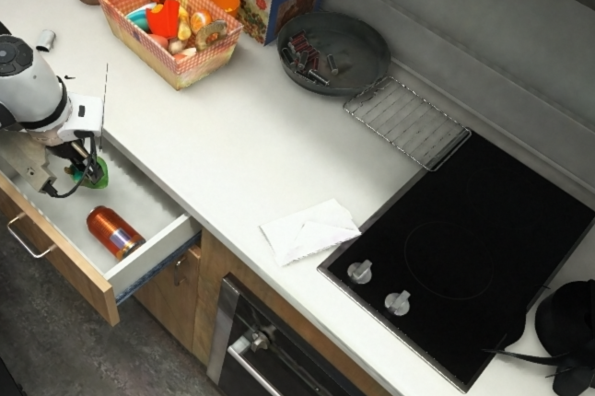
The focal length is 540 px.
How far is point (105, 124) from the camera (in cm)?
104.9
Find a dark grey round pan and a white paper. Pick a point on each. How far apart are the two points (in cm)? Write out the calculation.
Dark grey round pan: at (352, 56), depth ≈ 119.6 cm
White paper: at (332, 227), depth ≈ 94.9 cm
Gap in the image plane ≈ 40.5 cm
Depth gap = 119.6 − 94.9 = 24.7 cm
Total distance = √(gap in the image plane² + depth gap²) = √(40.5² + 24.7²) = 47.4 cm
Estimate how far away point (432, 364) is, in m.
0.844
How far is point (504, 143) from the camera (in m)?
1.104
